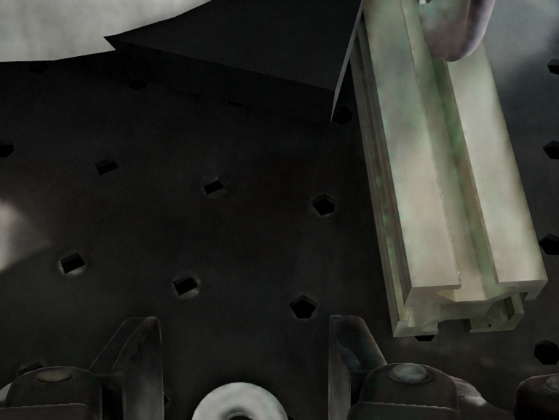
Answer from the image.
Order pixel column 405, row 23 and pixel column 485, row 418 by distance to the camera: which is closest? Answer: It looks like pixel column 485, row 418 is nearer.
I want to know how far pixel column 506, row 31 is from the camera. [millimeters] Answer: Around 210 mm.
Estimate the distance from the camera to pixel column 166, row 256. [millimeters] Answer: About 177 mm from the camera.
Work out how far pixel column 229, row 315 is from the camera's viewpoint. [millimeters] Answer: Close to 171 mm.
how far pixel column 54, row 209 from pixel column 368, row 39
[millimeters] Answer: That's roughly 79 mm.
Compute the depth of pixel column 54, row 209 in camera coordinates. [millimeters] Answer: Approximately 183 mm.
